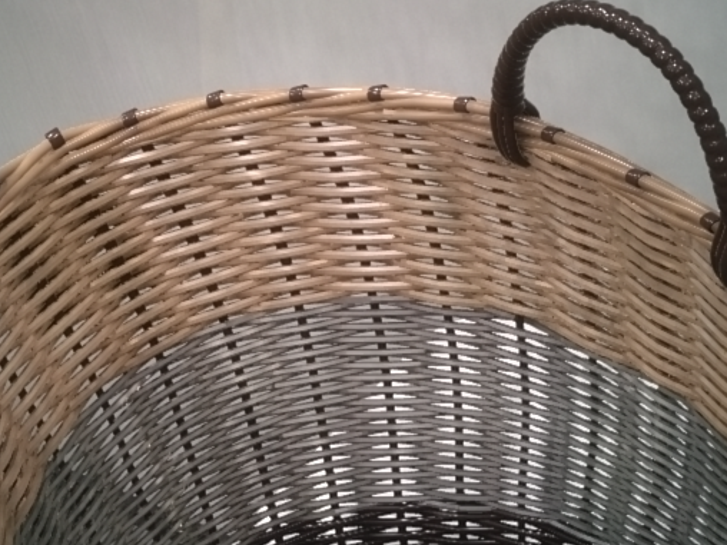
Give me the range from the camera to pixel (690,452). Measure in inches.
Roughly 33.6 inches

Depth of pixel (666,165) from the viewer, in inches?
Roughly 47.2 inches

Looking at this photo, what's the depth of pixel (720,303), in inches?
Roughly 30.4 inches

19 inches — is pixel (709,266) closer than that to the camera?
Nope

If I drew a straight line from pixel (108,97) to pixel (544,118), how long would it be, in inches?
Roughly 17.3 inches

